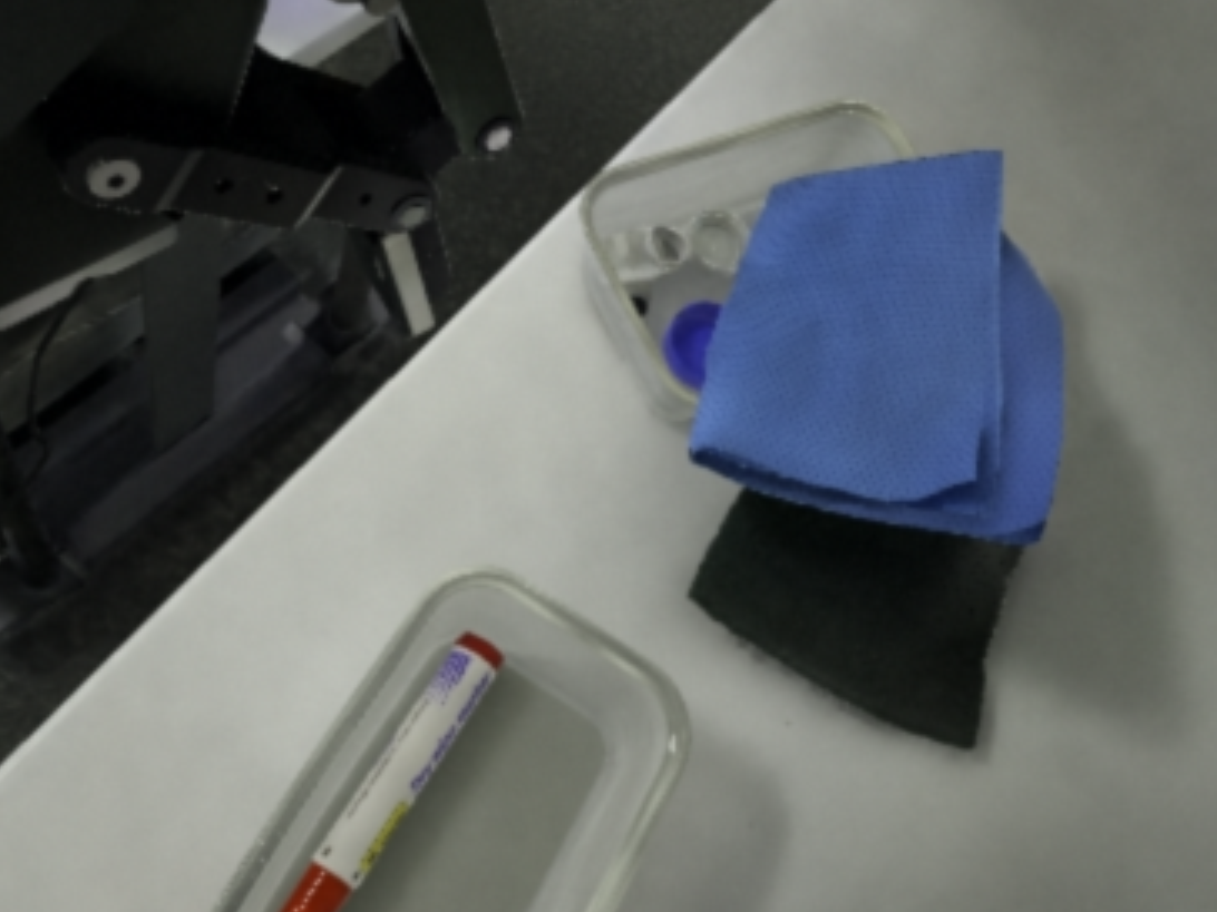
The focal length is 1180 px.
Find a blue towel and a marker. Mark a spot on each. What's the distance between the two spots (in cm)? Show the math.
Blue towel: at (901, 298), depth ≈ 49.5 cm
Marker: at (446, 713), depth ≈ 43.1 cm
Difference in the image plane ≈ 24.4 cm
Depth difference = 49.5 - 43.1 = 6.4 cm
Total distance = sqrt(difference in the image plane^2 + depth difference^2) = sqrt(24.4^2 + 6.4^2) = 25.2 cm
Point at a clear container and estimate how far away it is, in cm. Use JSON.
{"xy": [630, 202], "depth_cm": 51.6}
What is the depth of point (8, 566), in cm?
119.3
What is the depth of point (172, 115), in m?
0.157
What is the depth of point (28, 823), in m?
0.401
